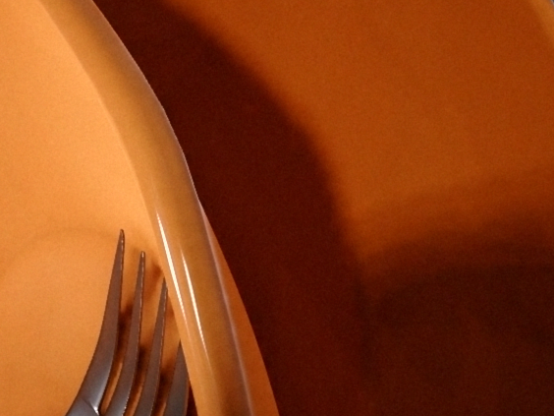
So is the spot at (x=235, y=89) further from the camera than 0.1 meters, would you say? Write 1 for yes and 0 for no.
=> 1
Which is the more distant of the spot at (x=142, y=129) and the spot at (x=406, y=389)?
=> The spot at (x=406, y=389).
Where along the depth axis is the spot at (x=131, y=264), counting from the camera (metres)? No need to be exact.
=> 0.14 meters.
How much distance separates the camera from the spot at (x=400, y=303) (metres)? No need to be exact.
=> 0.11 meters.
